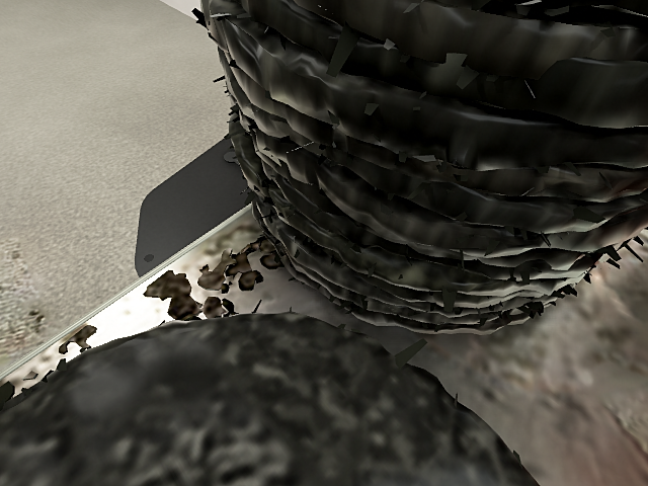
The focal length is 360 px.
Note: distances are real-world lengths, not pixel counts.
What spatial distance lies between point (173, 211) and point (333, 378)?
50.0cm

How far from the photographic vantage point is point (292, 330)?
0.433 feet

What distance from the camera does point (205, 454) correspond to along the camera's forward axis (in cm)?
10.6

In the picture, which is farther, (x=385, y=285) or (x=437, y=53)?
(x=385, y=285)

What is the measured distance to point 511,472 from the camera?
107mm

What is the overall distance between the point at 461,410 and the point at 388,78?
10.3cm

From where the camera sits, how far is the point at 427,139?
8.4cm

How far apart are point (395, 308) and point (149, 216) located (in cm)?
49.5

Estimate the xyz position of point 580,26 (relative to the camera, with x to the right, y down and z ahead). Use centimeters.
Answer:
(4.4, -3.7, 6.2)

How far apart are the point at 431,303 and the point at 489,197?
6.2 cm

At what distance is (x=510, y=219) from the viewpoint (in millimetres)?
97

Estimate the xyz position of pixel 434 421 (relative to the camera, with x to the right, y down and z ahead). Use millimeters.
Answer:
(35, 57, 115)

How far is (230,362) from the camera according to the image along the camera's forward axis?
0.405 ft

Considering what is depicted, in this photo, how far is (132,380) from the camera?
0.12 m

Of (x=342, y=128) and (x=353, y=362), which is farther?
(x=353, y=362)

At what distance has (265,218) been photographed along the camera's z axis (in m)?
0.17

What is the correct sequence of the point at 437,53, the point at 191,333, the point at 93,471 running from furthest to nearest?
the point at 191,333, the point at 93,471, the point at 437,53
